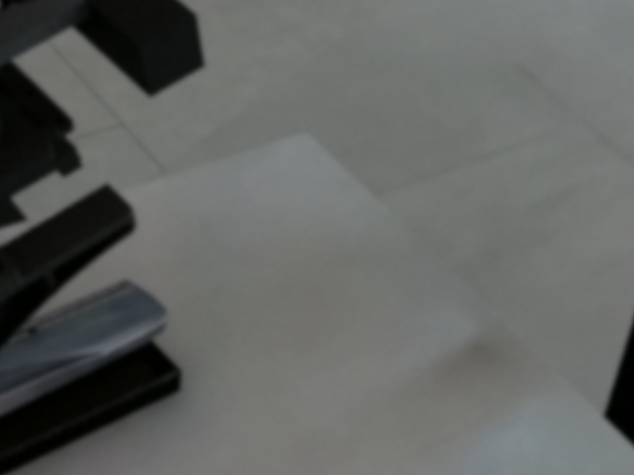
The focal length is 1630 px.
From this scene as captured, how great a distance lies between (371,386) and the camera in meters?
0.761

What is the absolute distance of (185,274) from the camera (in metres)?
0.808

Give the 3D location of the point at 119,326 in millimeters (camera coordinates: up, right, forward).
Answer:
(-39, -87, 712)

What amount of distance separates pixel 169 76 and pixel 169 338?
20.7 centimetres

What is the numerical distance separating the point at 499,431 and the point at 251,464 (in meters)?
0.117

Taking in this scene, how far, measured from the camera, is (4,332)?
61.7 centimetres

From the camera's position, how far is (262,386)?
755 millimetres

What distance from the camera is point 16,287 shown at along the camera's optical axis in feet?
1.910

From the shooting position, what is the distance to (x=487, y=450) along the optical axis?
2.418 feet

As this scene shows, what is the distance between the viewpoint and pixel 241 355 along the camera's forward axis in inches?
30.26

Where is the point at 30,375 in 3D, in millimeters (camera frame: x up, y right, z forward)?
(-58, -121, 683)

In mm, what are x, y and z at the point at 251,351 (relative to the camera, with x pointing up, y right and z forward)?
(-54, -31, 771)

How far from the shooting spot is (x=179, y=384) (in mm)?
742

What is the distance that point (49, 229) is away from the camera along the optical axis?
0.598 metres
